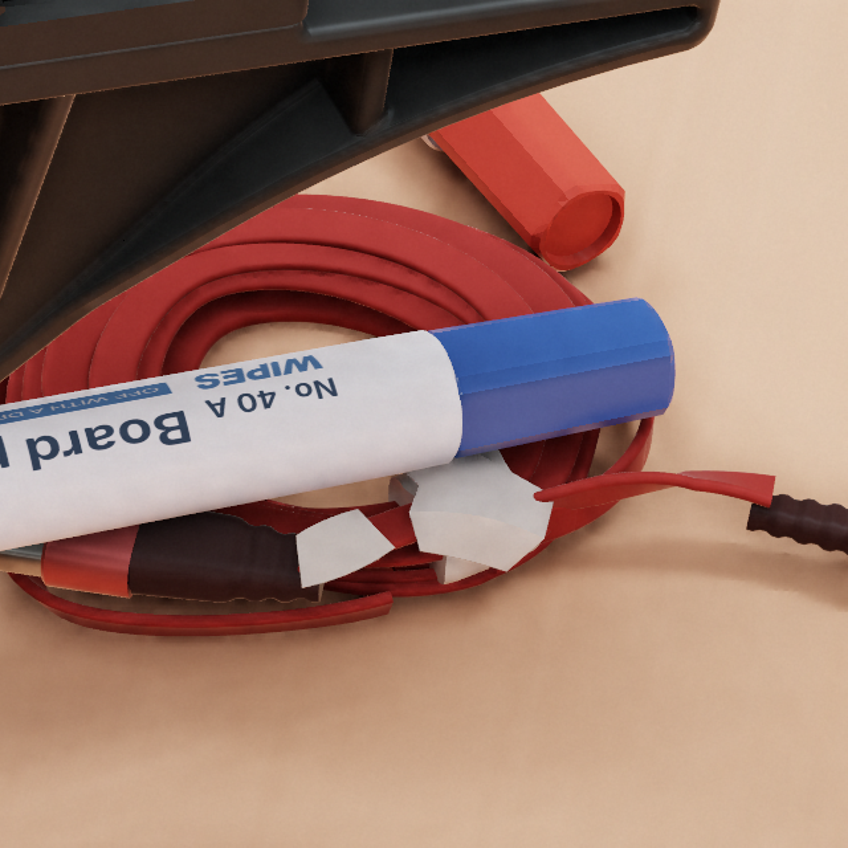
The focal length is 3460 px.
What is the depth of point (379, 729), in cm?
44.5
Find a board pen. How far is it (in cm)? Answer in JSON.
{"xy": [386, 414], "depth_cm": 44.7}
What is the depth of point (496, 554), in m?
0.451
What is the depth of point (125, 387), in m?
0.444
